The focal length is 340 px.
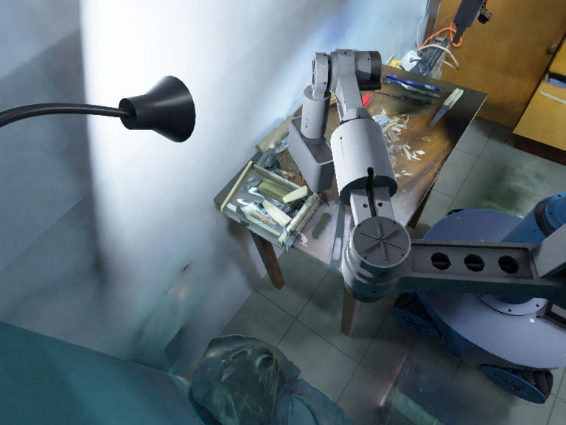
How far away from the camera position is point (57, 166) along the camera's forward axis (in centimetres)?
56.0

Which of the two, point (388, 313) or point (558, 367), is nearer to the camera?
point (558, 367)

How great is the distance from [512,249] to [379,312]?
1063 millimetres

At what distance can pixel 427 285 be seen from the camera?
1.379 ft

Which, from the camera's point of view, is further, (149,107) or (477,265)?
(477,265)

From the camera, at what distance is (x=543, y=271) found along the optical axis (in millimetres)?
379

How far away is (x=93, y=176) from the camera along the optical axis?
0.621 meters

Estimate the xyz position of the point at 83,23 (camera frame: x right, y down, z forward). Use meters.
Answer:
(-0.290, -0.274, 0.495)

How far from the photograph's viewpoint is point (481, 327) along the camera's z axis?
1.069 metres

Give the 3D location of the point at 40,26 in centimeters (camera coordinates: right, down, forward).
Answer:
(-32.4, -24.8, 45.6)

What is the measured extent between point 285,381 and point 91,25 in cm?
99.0

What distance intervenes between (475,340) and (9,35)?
1286mm

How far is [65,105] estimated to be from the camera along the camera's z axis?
0.295m

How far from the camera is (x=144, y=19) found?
0.564 metres

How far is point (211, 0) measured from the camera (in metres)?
0.652

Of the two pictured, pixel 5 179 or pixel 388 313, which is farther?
pixel 388 313

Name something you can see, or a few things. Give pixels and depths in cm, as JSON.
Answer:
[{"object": "crumpled dark green bag", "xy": [246, 368], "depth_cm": 98.9}, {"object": "flat grey metal strip", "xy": [341, 218], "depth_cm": 83.0}]

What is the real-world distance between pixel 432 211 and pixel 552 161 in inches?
26.26
